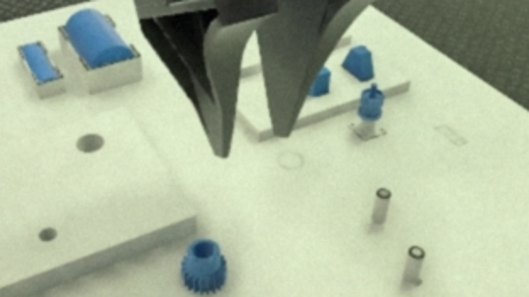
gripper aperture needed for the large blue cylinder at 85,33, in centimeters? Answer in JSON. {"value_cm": 3.0}
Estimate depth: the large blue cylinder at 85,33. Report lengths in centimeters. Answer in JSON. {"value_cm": 46.9}
